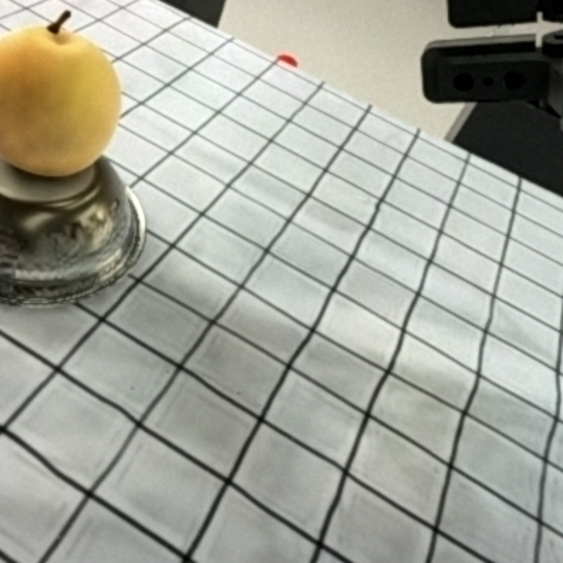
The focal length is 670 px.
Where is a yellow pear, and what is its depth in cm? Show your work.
Location: (33, 73)
Edge pixels: (13, 31), (82, 169)
Size in pixels = sqrt((82 - 13)**2 + (169 - 31)**2) = 154 px
Real size ~ 7.5 cm
Distance from the camera = focal length * real size / size in pixels = 670 * 7.5 / 154 = 32.6 cm
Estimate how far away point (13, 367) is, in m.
0.317
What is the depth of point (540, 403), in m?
0.394
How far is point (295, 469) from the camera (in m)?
0.318
